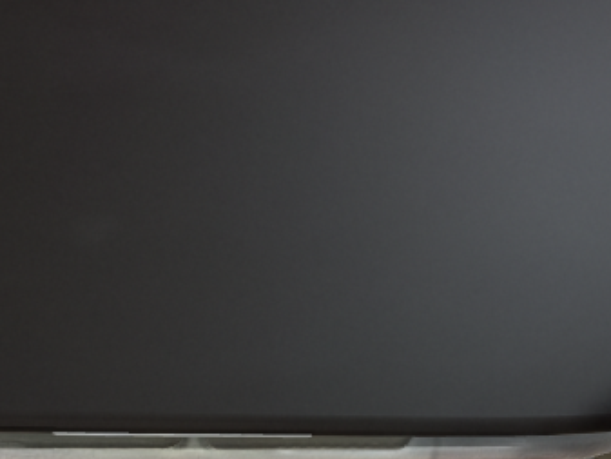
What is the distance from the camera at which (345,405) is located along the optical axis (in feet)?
0.843

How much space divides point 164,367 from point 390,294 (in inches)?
2.13

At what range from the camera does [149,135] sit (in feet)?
0.830

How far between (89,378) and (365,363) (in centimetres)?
6.1

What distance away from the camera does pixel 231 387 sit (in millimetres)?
250

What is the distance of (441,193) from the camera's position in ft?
0.887

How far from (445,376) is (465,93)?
6.7 cm

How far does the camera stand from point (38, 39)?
0.817ft

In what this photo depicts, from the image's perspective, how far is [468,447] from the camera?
0.278 meters

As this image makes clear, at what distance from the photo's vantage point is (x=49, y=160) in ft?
0.808

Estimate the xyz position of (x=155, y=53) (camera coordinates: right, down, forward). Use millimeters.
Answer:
(-33, -38, 256)

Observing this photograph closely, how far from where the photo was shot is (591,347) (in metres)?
0.276

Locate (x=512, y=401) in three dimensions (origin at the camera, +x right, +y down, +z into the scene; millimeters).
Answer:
(48, 40, 268)

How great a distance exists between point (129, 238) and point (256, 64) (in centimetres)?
4.9

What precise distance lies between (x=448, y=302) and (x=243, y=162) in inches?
2.25

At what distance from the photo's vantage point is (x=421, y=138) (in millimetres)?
271

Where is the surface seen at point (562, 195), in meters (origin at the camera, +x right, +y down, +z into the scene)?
(0.062, -0.008, 0.279)
